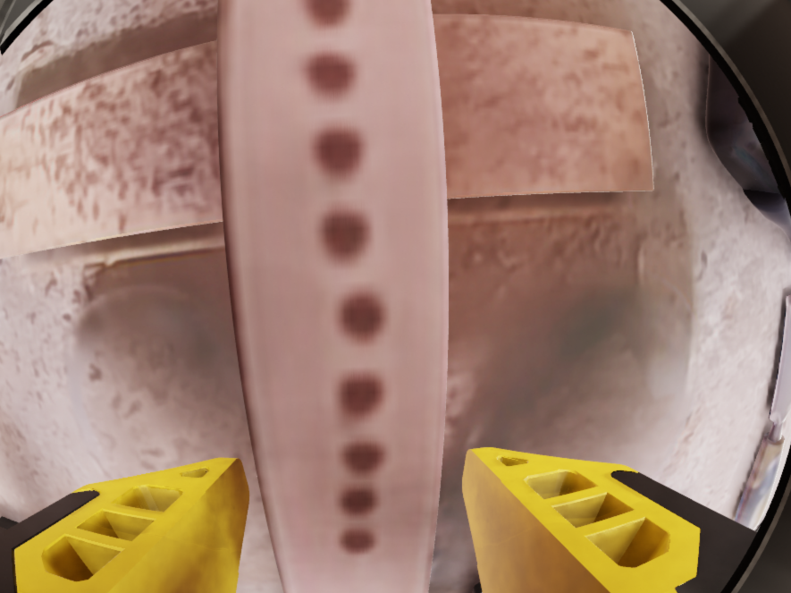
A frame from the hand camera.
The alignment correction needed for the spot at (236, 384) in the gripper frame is 63 mm left and 49 mm down.
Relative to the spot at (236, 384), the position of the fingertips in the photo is lower.
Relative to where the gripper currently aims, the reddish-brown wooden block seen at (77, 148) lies 135 mm left and 82 mm up.
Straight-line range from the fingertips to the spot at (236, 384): 141 mm.
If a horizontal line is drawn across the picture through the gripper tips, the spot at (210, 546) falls below it.
